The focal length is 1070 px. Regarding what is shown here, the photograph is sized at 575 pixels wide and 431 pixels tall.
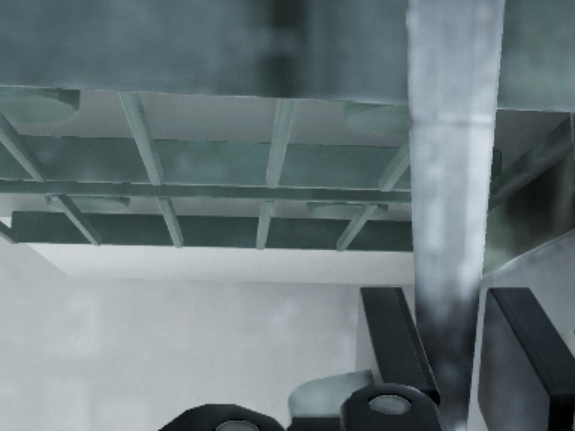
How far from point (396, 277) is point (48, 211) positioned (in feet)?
2.63

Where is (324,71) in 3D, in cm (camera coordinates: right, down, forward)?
(0.7, -2.9, 21.1)

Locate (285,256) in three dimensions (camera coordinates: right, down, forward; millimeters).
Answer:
(-3, 62, 1614)

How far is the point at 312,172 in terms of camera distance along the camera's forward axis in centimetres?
86.4

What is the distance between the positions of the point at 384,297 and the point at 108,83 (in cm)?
7.6

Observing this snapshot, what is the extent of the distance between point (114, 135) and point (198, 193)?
0.323 feet

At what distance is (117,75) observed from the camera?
0.21 meters

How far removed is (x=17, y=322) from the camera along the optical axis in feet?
6.34

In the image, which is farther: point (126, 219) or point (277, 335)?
point (277, 335)

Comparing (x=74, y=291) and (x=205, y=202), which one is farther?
(x=74, y=291)

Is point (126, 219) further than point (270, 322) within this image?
No

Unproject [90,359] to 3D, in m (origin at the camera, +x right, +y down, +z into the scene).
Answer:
(-0.355, 0.260, 1.927)

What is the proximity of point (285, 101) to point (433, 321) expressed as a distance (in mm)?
451

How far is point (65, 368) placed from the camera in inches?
75.66

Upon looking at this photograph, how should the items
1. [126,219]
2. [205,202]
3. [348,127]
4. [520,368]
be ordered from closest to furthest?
[520,368], [348,127], [205,202], [126,219]

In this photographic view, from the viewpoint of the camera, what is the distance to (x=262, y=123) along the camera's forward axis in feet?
2.66

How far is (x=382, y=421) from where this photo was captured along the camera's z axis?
121 mm

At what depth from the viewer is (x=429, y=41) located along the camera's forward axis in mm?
172

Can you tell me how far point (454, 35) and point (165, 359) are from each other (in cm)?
180.3

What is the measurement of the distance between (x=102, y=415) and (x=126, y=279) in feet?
0.81

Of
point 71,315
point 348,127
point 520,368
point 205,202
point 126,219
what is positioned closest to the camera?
point 520,368

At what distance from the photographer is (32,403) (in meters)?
1.91

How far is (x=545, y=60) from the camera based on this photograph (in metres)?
0.22
